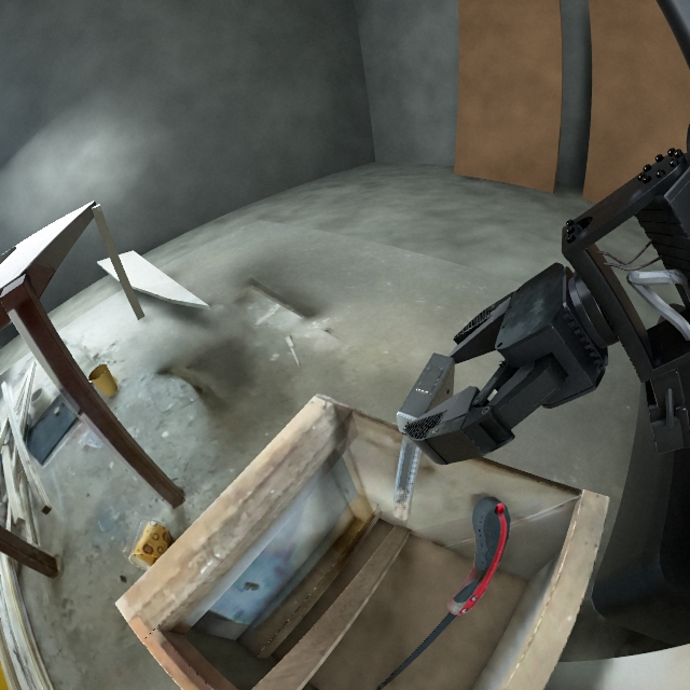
distance camera the mustard-brown cup at pixel (106, 382)
(Unit: inches) Number only.
Answer: 35.7
From where the camera stands, is point (605, 294) or the long brown wooden strip at pixel (332, 628) closer?
Answer: point (605, 294)
I want to know how far the red handled pruning saw at pixel (490, 520) is from the camera. (Unit: inches) Number only.
Answer: 10.7
I need to know if point (297, 391) is closer than 67 inches to the camera. Write 1 for yes and 0 for no.
Answer: 1
